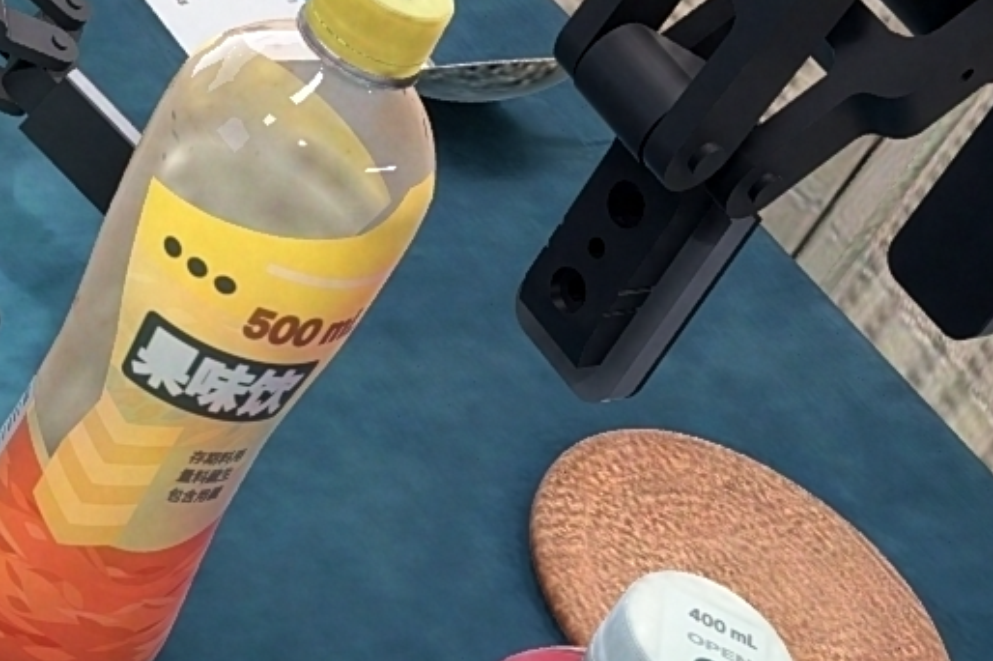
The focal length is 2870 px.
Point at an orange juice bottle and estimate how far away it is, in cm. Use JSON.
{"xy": [41, 540], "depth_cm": 71.1}
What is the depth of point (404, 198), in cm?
66.1
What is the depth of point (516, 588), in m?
0.872
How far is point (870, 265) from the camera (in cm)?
135.2
